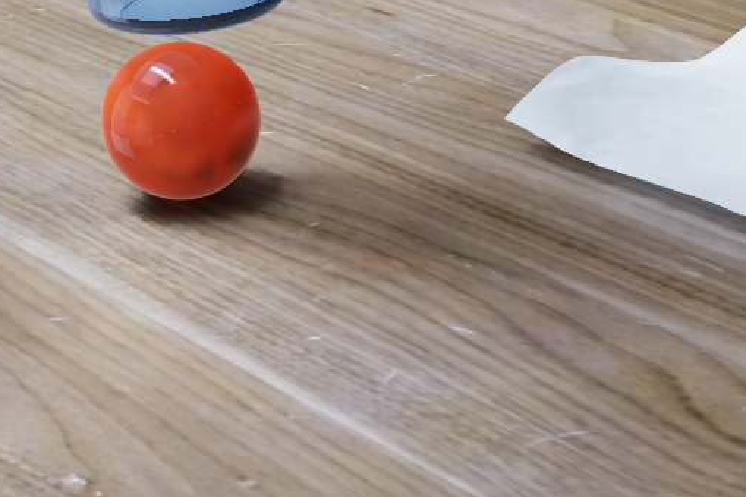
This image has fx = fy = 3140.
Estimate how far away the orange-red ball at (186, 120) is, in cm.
106.6
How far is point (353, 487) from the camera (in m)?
0.876
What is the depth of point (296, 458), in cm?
89.5
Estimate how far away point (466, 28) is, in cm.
123.8
